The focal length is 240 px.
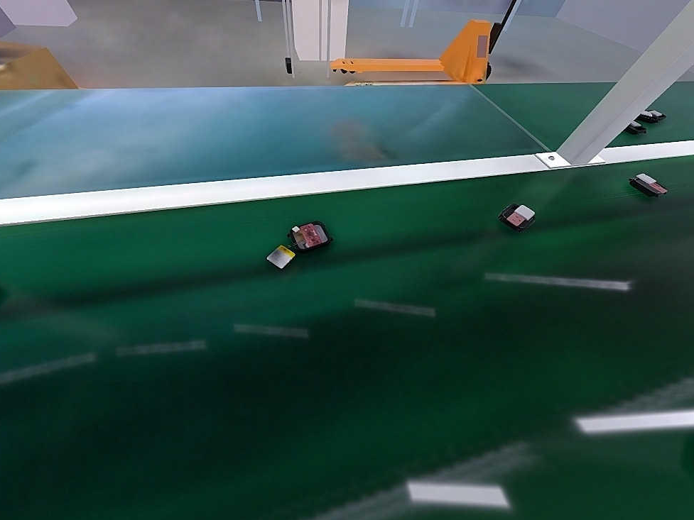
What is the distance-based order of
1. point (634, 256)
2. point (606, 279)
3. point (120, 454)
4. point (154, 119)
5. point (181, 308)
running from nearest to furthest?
point (120, 454), point (181, 308), point (606, 279), point (634, 256), point (154, 119)

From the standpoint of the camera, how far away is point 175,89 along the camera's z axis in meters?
0.444

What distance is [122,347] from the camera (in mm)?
201

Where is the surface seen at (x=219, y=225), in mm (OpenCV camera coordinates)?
(-154, -43, 282)

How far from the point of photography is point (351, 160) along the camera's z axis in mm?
374

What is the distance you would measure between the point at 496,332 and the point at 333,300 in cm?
16.6

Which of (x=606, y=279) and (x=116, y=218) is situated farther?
(x=606, y=279)

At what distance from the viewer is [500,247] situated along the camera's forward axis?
1.004 feet

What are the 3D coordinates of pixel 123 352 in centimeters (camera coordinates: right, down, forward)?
(-19.0, 7.8, 19.9)

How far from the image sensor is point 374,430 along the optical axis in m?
0.189

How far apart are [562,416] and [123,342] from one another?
0.381 meters

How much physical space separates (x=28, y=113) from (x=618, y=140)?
1071 millimetres

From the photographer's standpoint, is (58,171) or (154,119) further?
(154,119)

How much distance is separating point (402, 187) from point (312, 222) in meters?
0.154

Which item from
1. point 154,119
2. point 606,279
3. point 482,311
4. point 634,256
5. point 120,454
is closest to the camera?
point 120,454

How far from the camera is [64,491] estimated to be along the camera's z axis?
0.505ft

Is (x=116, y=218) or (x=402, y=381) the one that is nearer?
(x=402, y=381)

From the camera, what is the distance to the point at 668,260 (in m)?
0.322

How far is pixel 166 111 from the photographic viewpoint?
1.312 ft

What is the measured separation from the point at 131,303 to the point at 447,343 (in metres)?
0.304

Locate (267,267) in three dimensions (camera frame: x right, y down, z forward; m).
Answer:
(-0.087, 0.007, 0.257)

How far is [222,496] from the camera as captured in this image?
0.161 m

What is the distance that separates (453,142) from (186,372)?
50.8 centimetres
